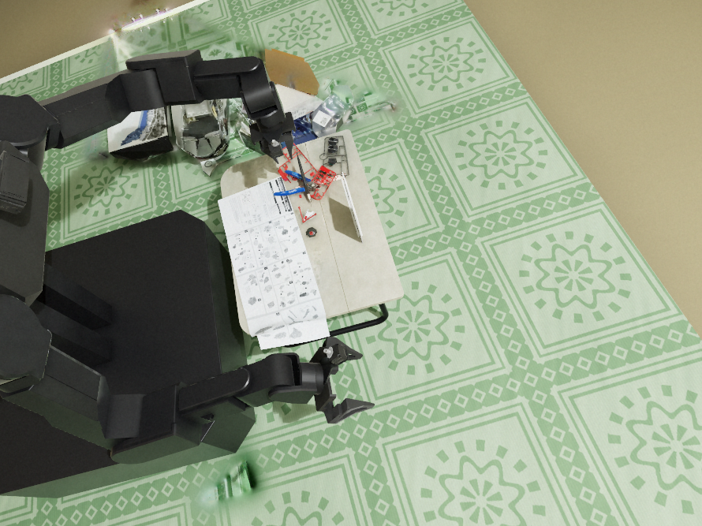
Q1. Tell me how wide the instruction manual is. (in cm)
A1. 18 centimetres

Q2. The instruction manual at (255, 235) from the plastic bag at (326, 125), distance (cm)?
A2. 52 centimetres

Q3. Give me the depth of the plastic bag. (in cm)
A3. 156 centimetres

